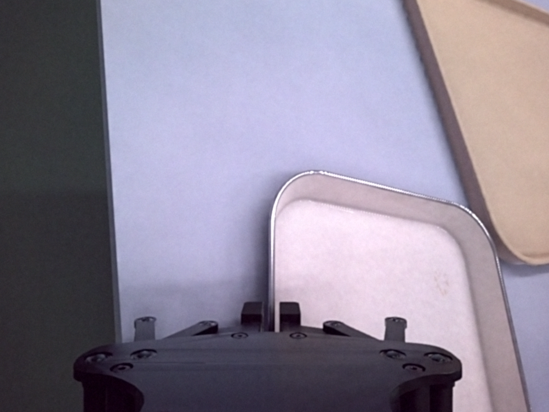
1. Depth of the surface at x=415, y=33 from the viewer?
Roughly 30.4 centimetres.
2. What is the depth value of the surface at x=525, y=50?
Roughly 38.7 centimetres.
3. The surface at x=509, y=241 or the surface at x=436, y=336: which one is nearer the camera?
The surface at x=436, y=336.
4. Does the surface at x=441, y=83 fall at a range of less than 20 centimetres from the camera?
No.
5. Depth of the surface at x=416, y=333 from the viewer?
Roughly 20.4 centimetres.
